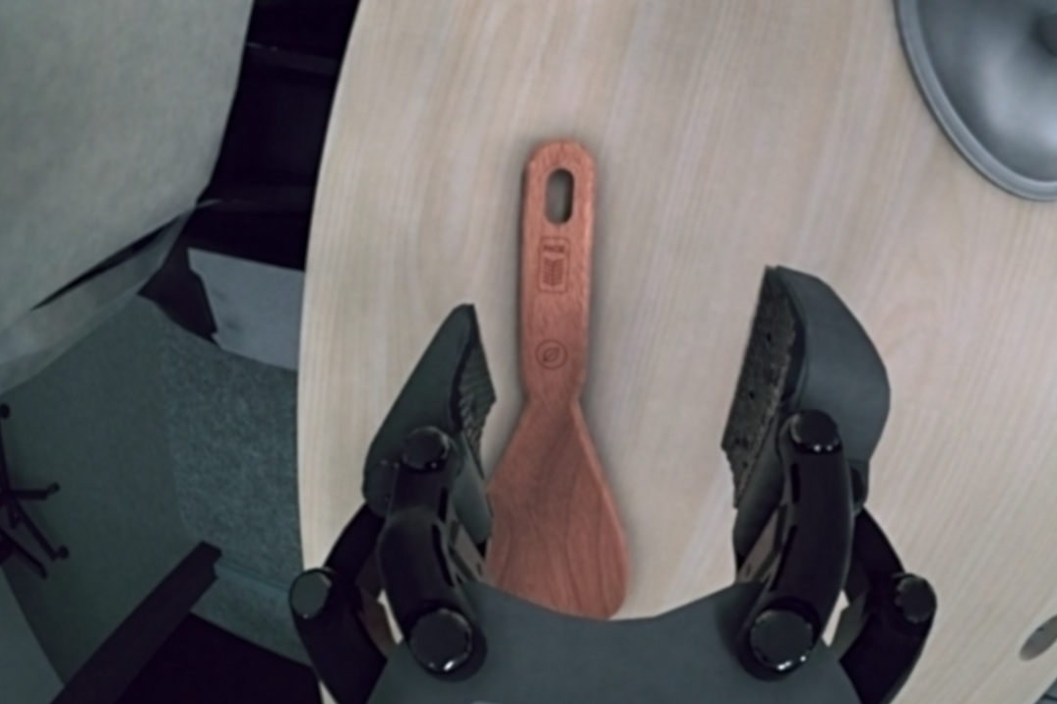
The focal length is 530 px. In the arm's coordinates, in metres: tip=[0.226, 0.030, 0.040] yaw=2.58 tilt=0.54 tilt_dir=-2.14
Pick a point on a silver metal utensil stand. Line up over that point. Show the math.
Silver metal utensil stand: pixel (1035, 80)
Going straight down, the gripper lands at: (613, 267)
Gap right in the picture ~ 0.180 m
Gap up in the picture ~ 0.092 m
Picture right, in the arm's axes = (cos(yaw), sin(yaw)) = (cos(2.58), sin(2.58)) = (-0.846, 0.533)
Picture up, in the arm's axes = (-sin(yaw), cos(yaw)) = (-0.533, -0.846)
Move = gap right * picture right + gap up * picture up = 0.180 * (-0.846, 0.533) + 0.092 * (-0.533, -0.846) = (-0.201, 0.018) m
Goal = tip + move = (0.226, 0.030) + (-0.201, 0.018) = (0.025, 0.048) m
Distance to move = sqrt((-0.201)**2 + 0.018**2) = 0.202 m
Already lined up (within 0.02 m)? 0.202 >= 0.02, so no
